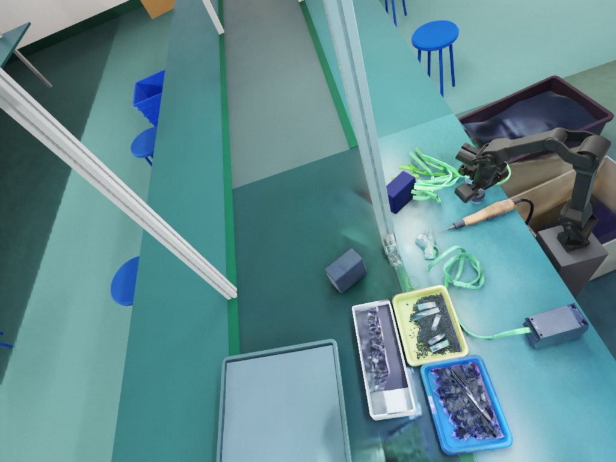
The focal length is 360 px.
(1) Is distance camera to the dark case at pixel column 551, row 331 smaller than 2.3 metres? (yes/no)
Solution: Yes
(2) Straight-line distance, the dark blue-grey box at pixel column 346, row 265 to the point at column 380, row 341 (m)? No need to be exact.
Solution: 0.3 metres
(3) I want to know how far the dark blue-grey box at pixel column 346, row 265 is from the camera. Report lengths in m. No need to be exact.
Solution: 1.3 metres
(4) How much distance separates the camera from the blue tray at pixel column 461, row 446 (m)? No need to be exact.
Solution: 1.0 metres
